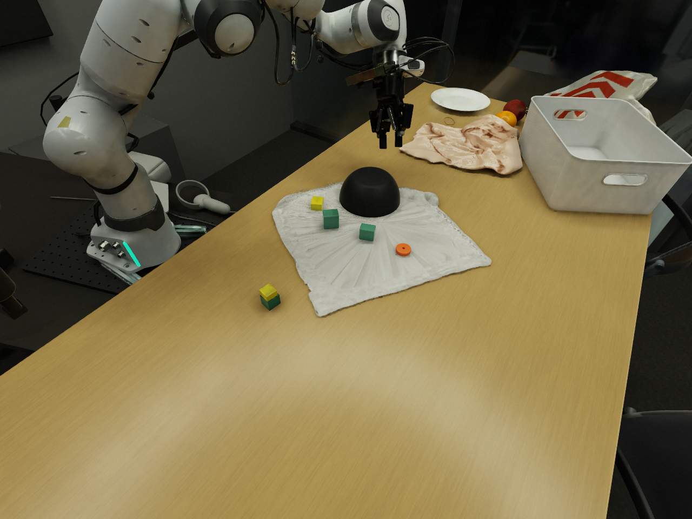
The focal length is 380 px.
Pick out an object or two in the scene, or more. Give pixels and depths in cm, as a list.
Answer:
- light grey handle (217, 207): 111.1 cm
- pink cloth (454, 148): 121.2 cm
- white plate (474, 99): 152.6 cm
- black bowl (377, 187): 96.0 cm
- white towel (434, 254): 89.3 cm
- white plastic bin (596, 151): 125.5 cm

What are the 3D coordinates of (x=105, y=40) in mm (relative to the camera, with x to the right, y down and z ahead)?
(-380, -346, 598)

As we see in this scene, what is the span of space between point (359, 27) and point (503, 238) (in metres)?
0.602

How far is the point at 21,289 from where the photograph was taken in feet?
2.991

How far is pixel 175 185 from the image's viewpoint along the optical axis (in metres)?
1.218

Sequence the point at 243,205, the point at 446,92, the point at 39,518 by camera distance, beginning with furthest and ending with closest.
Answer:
the point at 446,92 → the point at 243,205 → the point at 39,518

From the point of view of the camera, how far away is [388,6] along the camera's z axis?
85.8 centimetres

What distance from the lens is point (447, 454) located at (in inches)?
22.98

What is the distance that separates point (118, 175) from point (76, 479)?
1.727ft

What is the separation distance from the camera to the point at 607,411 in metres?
0.636

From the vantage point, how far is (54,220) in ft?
3.534

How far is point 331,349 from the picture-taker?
0.710m

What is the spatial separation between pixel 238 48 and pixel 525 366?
754 mm

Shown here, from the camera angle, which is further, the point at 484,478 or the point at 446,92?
the point at 446,92

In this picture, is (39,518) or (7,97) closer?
(39,518)

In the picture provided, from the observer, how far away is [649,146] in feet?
3.433

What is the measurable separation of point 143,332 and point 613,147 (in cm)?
140.1

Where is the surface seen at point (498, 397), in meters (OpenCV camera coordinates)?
(0.262, 0.237, 0.650)
